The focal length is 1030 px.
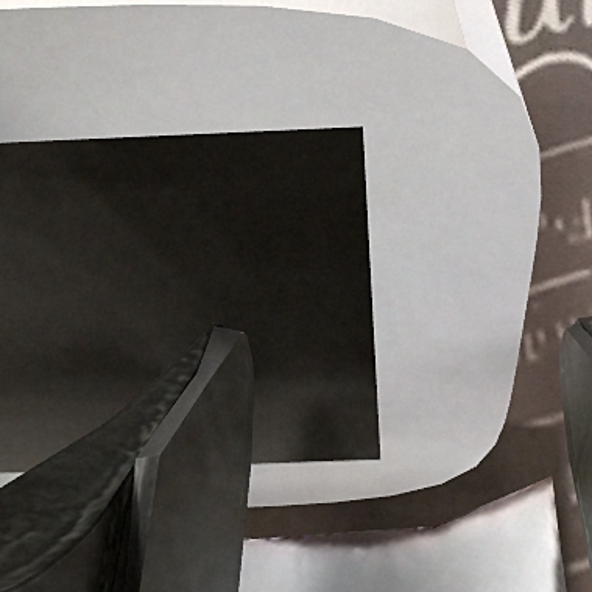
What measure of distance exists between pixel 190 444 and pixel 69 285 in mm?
93

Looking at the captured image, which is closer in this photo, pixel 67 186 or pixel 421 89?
pixel 421 89

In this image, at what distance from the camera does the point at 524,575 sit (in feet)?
0.542

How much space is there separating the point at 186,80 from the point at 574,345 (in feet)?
0.211

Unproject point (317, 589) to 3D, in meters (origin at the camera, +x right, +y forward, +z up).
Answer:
(0.004, 0.170, -0.048)

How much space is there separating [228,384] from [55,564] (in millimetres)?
57

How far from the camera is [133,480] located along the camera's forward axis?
9.6cm

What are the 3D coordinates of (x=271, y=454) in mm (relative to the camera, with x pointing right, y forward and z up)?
(-4, 170, -26)

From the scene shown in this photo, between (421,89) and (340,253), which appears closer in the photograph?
(421,89)

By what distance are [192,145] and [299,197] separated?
0.027m

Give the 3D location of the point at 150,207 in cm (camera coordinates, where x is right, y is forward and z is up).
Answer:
(-2.8, 20.2, 1.7)

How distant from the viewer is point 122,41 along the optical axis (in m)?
0.095

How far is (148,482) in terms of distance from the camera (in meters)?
0.094

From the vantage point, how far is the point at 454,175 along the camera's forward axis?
0.359ft

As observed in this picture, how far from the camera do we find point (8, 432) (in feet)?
0.581

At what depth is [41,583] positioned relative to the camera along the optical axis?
72 mm

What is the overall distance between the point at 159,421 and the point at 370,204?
33 mm

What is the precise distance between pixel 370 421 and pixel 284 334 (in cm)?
2.3

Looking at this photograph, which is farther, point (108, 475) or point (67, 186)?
point (67, 186)

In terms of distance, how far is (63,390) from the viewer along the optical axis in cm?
18.1

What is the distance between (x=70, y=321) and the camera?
0.619 feet
